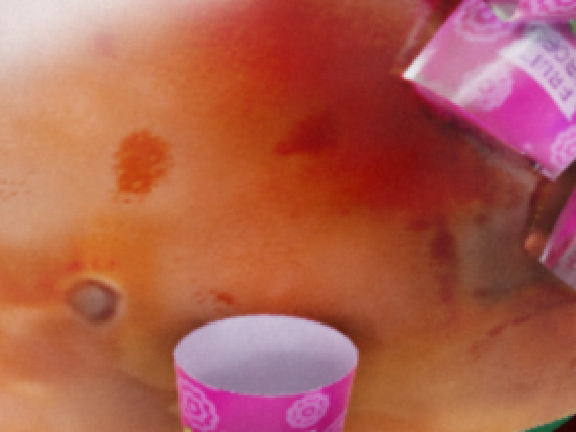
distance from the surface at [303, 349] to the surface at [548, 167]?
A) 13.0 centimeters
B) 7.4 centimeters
B) 7.4 centimeters
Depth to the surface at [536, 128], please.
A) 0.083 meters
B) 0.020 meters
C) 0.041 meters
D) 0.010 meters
A) 0.083 meters
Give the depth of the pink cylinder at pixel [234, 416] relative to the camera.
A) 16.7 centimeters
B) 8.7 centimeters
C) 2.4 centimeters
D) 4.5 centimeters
B) 8.7 centimeters
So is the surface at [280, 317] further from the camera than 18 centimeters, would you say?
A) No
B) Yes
A) No
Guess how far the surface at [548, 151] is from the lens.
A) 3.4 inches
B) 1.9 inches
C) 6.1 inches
A) 3.4 inches
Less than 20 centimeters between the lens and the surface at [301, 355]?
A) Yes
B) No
A) Yes
